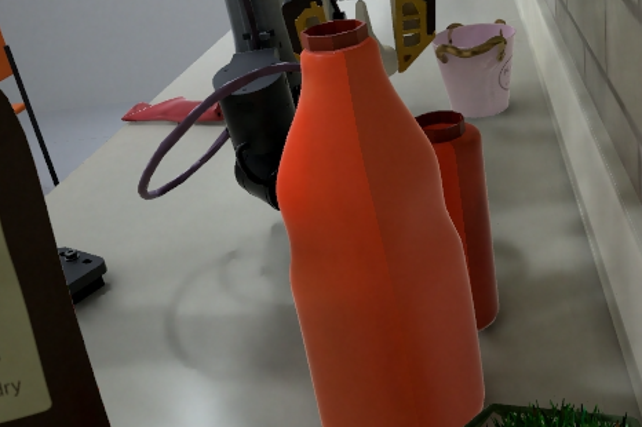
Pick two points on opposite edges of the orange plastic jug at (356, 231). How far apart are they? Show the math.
True size ≈ 8.3 cm
Edges: (289, 243), (450, 216)
Size in pixels = sqrt((450 - 289)^2 + (243 - 216)^2) = 163 px
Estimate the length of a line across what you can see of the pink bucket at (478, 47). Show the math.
True size ≈ 8.4 cm
Edges: (441, 72), (512, 66)
Size in pixels = sqrt((512 - 441)^2 + (72 - 66)^2) = 71 px
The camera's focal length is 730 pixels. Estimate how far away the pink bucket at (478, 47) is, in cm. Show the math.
Distance from the camera = focal length * true size / size in pixels = 730 * 8.4 / 71 = 86.4 cm
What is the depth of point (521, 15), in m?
1.265
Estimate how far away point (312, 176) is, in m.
0.335
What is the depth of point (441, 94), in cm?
95.7
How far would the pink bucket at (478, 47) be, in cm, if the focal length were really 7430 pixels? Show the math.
Distance from the camera = focal length * true size / size in pixels = 7430 * 8.4 / 71 = 879.0 cm
